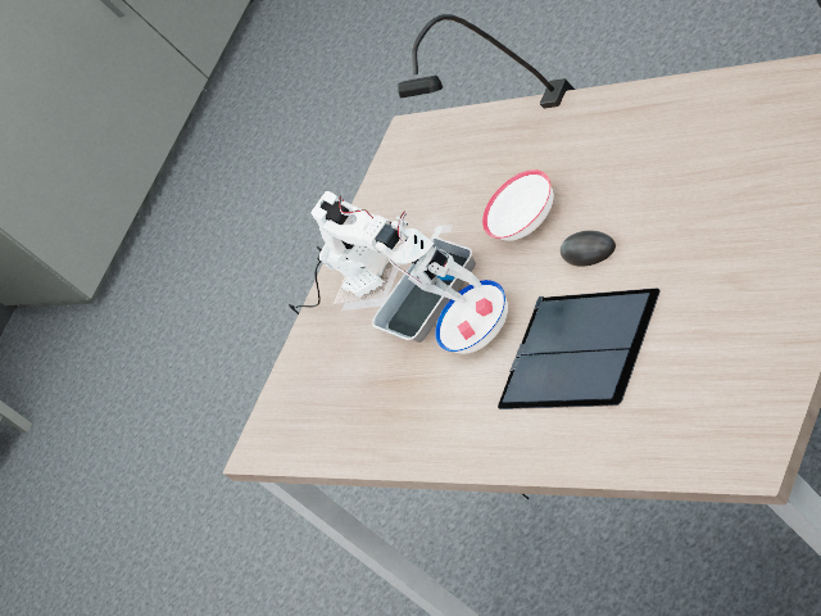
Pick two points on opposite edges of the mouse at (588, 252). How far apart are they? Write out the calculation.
Physical size ≈ 5.7 cm
Edge pixels: (584, 231), (591, 265)
Size in pixels = √((591 − 584)² + (265 − 231)²) = 35 px
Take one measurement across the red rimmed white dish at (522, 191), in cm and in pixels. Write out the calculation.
Physical size ≈ 14.1 cm
Edge pixels: (490, 235), (548, 177)
Size in pixels = √((548 − 490)² + (235 − 177)²) = 82 px
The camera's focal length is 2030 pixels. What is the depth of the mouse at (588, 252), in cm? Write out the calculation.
Depth = focal length × physical size / size in pixels = 2030 × 5.7 / 35 = 330.6 cm
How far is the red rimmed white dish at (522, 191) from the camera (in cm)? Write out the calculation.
Depth = focal length × physical size / size in pixels = 2030 × 14.1 / 82 = 349.1 cm
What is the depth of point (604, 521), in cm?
402.1
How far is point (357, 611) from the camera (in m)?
4.341
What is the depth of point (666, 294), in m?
3.133
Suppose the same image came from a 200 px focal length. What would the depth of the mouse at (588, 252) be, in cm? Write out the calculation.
Depth = focal length × physical size / size in pixels = 200 × 5.7 / 35 = 32.6 cm
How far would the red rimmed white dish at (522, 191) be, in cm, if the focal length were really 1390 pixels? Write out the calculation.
Depth = focal length × physical size / size in pixels = 1390 × 14.1 / 82 = 239.0 cm
